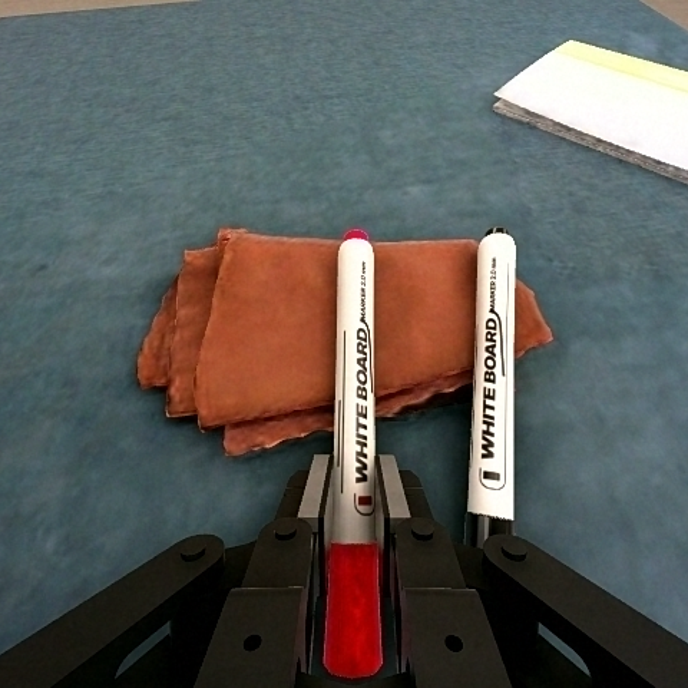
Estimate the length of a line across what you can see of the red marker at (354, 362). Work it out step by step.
True size ≈ 11.4 cm
Opposite edges: (354, 231), (354, 544)
Size in the image = 544 − 231 = 313 px
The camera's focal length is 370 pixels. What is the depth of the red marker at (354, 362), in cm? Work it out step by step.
Depth = focal length × true size / size in the image = 370 × 11.4 / 313 = 13.5 cm
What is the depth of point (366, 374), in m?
0.130
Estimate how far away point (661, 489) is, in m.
0.135
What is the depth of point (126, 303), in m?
0.181
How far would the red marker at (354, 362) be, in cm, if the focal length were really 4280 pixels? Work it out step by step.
Depth = focal length × true size / size in the image = 4280 × 11.4 / 313 = 155.9 cm
